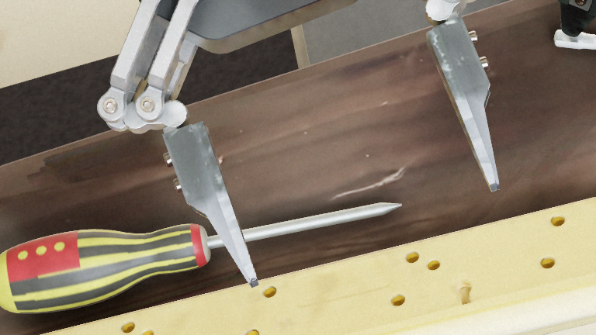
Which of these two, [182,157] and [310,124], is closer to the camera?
[182,157]

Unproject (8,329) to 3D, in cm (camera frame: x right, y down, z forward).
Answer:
(-13.6, 7.6, 113.7)

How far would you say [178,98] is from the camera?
1.875 meters

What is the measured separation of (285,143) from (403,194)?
73 mm

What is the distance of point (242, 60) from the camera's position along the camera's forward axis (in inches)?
74.17

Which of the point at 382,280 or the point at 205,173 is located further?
the point at 382,280

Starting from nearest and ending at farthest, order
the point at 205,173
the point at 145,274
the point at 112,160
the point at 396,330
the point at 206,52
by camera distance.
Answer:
the point at 205,173 < the point at 396,330 < the point at 145,274 < the point at 112,160 < the point at 206,52

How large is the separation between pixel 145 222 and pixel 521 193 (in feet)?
0.602

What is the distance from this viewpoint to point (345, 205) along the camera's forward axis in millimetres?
1131

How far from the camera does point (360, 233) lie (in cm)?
111.8

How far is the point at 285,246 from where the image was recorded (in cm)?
112.5

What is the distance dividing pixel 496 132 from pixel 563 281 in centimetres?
12.5

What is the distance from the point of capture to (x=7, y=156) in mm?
1884

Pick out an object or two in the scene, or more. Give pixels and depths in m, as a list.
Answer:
- large striped screwdriver (57, 283): 1.109 m

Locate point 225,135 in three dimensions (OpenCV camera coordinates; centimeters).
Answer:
(-3.5, -1.6, 118.2)

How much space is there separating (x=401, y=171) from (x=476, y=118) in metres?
0.297

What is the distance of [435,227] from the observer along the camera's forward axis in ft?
3.636

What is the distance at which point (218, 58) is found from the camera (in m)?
1.893
